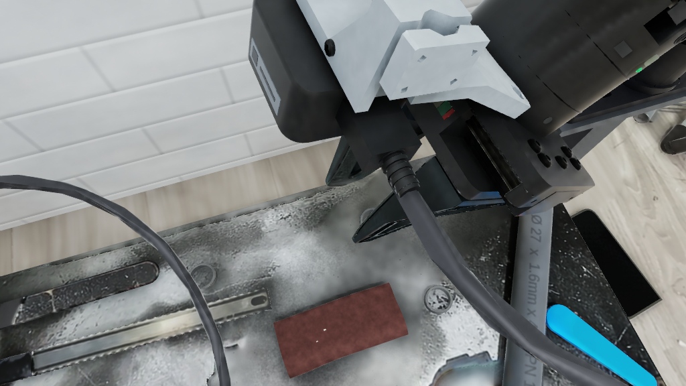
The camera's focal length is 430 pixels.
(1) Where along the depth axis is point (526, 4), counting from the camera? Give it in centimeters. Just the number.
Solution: 14.1
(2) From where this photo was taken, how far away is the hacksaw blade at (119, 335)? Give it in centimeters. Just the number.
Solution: 33.4
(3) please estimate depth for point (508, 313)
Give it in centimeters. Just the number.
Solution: 10.1
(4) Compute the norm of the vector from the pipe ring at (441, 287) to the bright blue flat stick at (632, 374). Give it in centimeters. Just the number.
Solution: 15.5
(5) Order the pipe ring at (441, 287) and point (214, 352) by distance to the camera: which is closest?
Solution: point (214, 352)
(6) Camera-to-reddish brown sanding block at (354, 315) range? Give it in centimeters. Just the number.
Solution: 32.7
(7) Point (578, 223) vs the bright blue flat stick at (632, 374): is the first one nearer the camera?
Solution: Nope.
